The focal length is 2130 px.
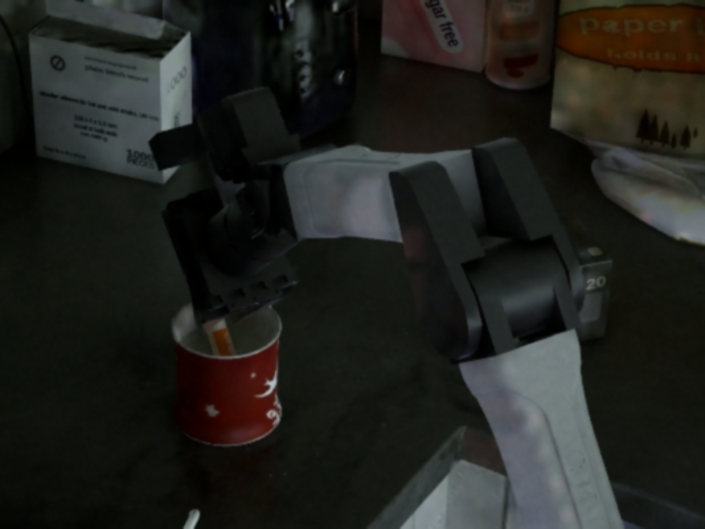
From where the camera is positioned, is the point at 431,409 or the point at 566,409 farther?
the point at 431,409

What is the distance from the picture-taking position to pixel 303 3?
214.0cm

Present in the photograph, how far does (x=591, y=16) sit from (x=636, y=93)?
9.0 cm

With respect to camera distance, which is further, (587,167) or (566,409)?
(587,167)

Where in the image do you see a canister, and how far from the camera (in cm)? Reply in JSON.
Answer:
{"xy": [511, 68], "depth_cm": 231.0}

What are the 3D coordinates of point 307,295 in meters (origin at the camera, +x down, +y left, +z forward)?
(0.029, 0.042, 1.984)

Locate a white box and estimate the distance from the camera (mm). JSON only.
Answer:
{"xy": [110, 53], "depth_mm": 2083}

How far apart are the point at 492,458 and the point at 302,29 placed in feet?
1.788

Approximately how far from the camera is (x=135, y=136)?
6.971ft

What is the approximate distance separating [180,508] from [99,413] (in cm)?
14.7

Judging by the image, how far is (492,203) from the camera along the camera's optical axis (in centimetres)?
138.0

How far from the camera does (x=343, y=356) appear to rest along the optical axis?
190.5cm

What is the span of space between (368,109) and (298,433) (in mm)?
568

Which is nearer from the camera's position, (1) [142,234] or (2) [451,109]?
(1) [142,234]

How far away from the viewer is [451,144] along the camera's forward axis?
222.3 cm

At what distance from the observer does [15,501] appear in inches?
67.99

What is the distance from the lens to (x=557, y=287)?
4.426ft

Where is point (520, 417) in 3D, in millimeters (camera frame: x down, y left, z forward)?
(96, -105, 1336)

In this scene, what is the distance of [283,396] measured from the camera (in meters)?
1.854
